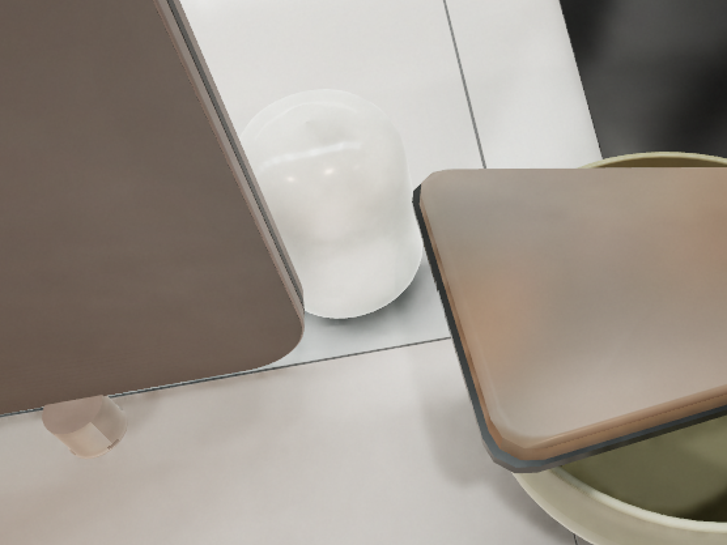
1. How far from the camera would you say the brown tray at (532, 307) is? (Unit: centimetres)
21.4 cm
2. Can you see whether the spot at pixel (249, 374) or the spot at pixel (426, 536) is farther from the camera?
The spot at pixel (249, 374)
3. Tell me whether the spot at pixel (492, 59) is closer to the camera than the spot at pixel (415, 510).
No
